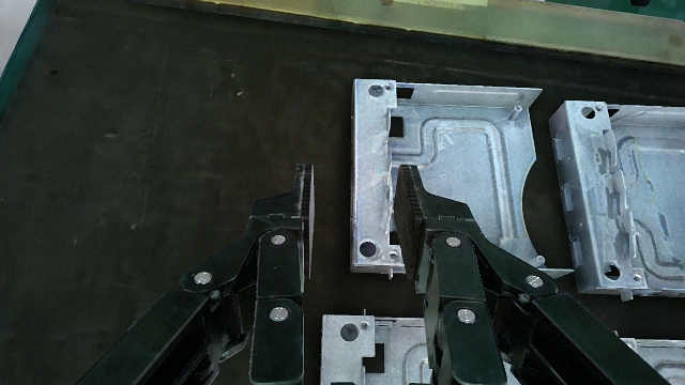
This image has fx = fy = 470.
The distance from the gripper fingertips to point 521,31 is what? Tell me briefly.
Answer:
The fingertips are 8.3 inches from point 521,31.
How big is the gap between the gripper tips and point 684,56? Tell me briefly.
Answer:
11.0 inches, roughly.
tcp to point 343,301 along the approach axis, how far
Tell me briefly.
Answer:
1.6 inches from the fingertips.
Operator question: how far should I jog the arm left/right and up/down to center on point 343,301? Tell me briefly.
Answer:
Needs 0.1 inches to the left and 3.6 inches down to point at point 343,301.
